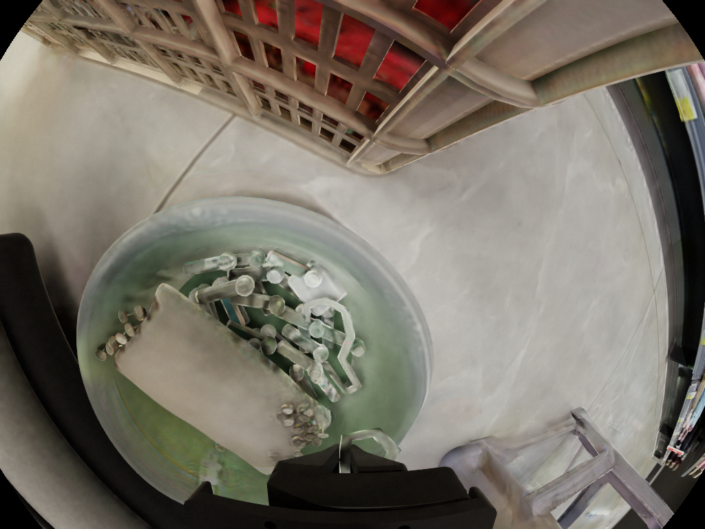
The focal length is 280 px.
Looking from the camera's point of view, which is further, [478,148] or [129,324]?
[478,148]

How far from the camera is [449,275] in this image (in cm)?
27.8

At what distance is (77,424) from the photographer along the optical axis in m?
0.141

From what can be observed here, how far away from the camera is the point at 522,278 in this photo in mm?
297

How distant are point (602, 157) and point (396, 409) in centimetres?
47.6

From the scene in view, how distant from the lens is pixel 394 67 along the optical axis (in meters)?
0.151

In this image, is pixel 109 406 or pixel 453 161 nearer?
pixel 109 406

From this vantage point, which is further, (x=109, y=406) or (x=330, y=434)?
(x=330, y=434)

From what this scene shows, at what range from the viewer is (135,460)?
0.487 ft

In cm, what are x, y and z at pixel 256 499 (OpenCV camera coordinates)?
(-9.3, 22.7, 19.3)

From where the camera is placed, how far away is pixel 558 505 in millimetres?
199

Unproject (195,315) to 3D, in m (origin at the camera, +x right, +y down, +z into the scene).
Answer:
(-0.109, 0.035, 0.173)

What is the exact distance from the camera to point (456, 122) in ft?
0.372

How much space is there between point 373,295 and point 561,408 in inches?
19.03

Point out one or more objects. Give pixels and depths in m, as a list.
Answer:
- beige tapered slab [182,359]: 0.174 m
- knobbed block [312,372]: 0.232 m
- hook [351,335]: 0.235 m
- plastic basket [454,96]: 0.085 m

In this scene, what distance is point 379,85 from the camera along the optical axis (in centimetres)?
9.9

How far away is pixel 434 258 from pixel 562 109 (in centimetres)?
30.0

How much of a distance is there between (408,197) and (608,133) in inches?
16.51
